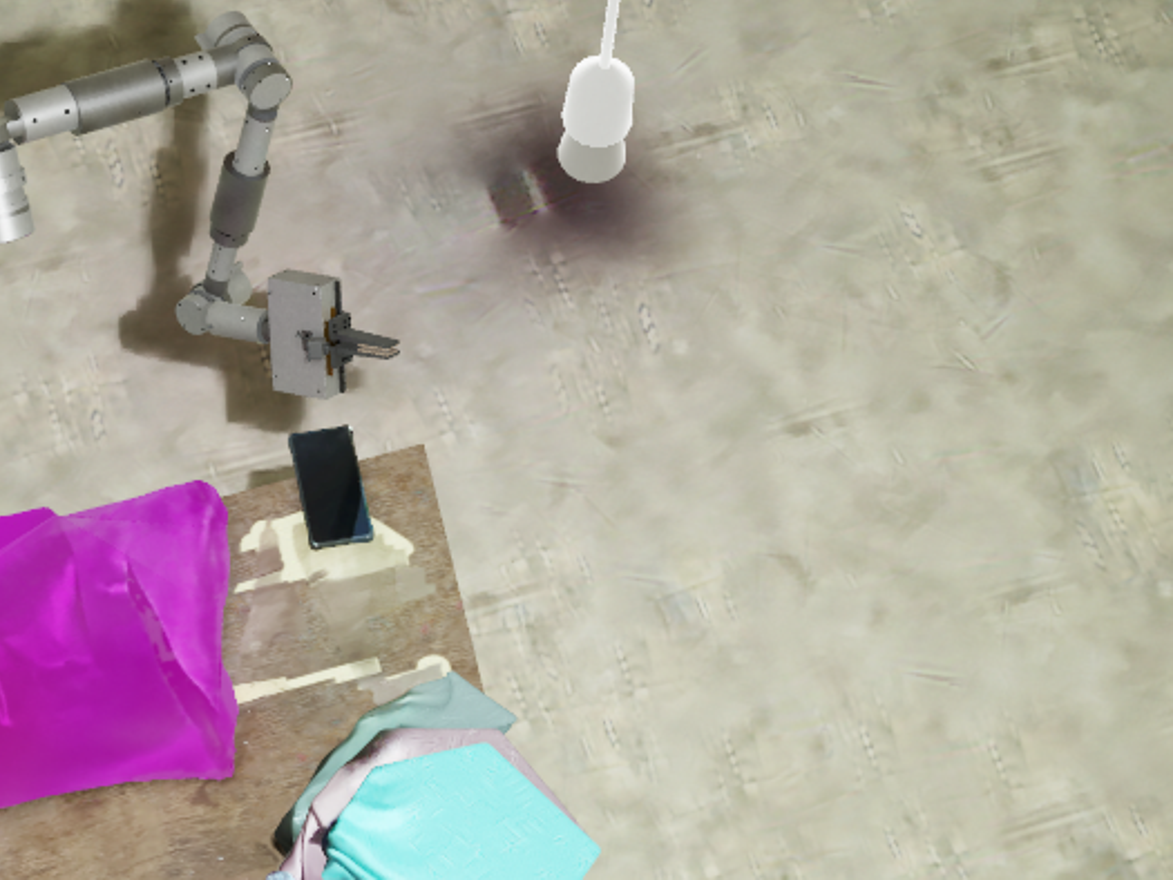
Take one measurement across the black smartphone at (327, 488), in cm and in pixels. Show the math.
Actual span ≈ 8.0 cm
Edges: (299, 494), (361, 481)
Apparent span = √((361 − 299)² + (494 − 481)²) = 63 px
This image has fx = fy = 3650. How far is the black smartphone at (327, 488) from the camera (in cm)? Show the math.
Depth = focal length × actual span ÷ apparent span = 3650 × 8.0 ÷ 63 = 463.5 cm
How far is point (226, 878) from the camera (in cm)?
434.3
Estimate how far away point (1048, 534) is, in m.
5.530
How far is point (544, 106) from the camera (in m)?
5.863
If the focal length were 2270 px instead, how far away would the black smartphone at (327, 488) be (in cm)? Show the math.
Depth = focal length × actual span ÷ apparent span = 2270 × 8.0 ÷ 63 = 288.3 cm
